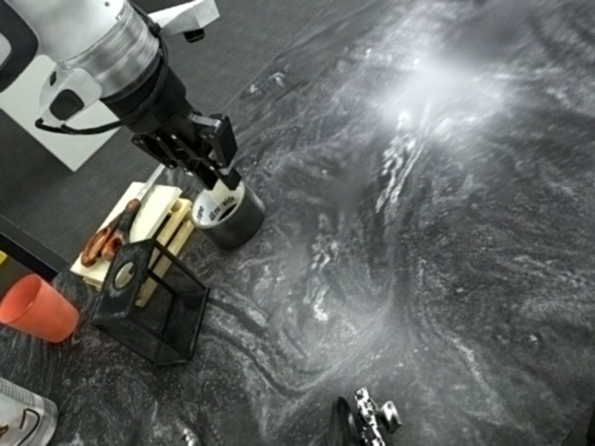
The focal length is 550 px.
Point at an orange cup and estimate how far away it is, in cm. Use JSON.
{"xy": [52, 309], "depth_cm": 73.9}
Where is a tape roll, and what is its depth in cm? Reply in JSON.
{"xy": [203, 211], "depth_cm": 74.4}
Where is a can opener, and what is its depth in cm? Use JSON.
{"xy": [342, 415], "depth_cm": 47.4}
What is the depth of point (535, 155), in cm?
57.8
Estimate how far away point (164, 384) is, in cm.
63.5
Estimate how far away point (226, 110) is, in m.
0.939
